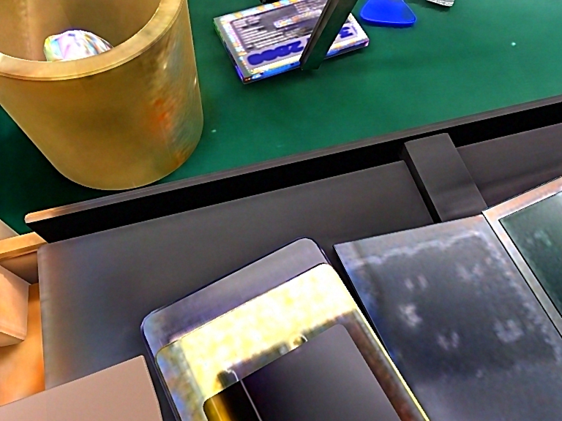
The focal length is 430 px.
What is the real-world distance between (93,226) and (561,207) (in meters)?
0.173

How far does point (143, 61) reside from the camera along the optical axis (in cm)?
16.6

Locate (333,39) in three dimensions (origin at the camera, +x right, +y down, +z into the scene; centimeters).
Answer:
(3.0, -9.9, 25.2)

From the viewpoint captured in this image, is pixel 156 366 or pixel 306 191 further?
pixel 306 191

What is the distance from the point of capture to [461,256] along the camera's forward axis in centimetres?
14.9

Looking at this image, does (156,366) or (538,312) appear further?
(538,312)

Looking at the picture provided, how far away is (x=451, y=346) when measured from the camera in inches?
5.47

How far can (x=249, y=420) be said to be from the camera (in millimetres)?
112

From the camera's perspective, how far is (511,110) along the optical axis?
0.589ft

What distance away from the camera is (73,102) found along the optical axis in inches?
6.57

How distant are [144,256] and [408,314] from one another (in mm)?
93

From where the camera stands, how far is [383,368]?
119 millimetres

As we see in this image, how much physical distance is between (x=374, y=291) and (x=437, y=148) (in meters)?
0.065

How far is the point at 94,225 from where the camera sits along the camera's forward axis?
0.163 m

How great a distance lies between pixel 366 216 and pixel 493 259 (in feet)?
0.149

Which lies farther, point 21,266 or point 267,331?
point 21,266

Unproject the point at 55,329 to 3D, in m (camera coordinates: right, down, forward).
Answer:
(-0.074, 0.039, 0.142)
